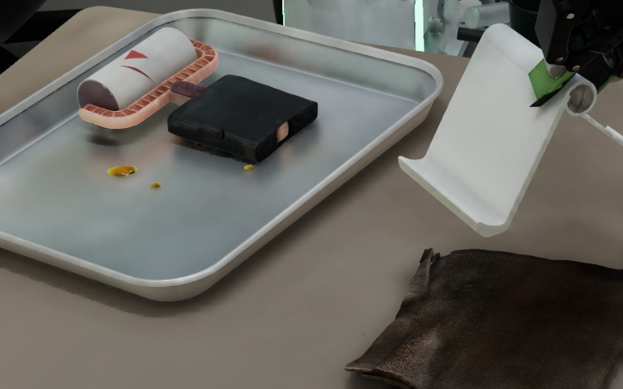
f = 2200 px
<question>How far is the spot at pixel column 451, row 24 from where the picture was taken? Give it in feet. Tell me briefly.</question>
<answer>Approximately 6.9 ft.</answer>
<question>Find the depth of the spot at pixel column 182, row 168. Give it in feet. Tell me briefly.</question>
<answer>The spot at pixel column 182, row 168 sits about 5.6 ft away.</answer>
<question>Tell me if the spot at pixel column 61, row 57 is farther away than the spot at pixel column 517, row 344. Return a boolean.</question>
<answer>True</answer>
<question>Please report the distance between the lens and the spot at pixel column 151, row 237. Give it in feet. Tell me briefly.</question>
<answer>Around 5.3 ft.</answer>
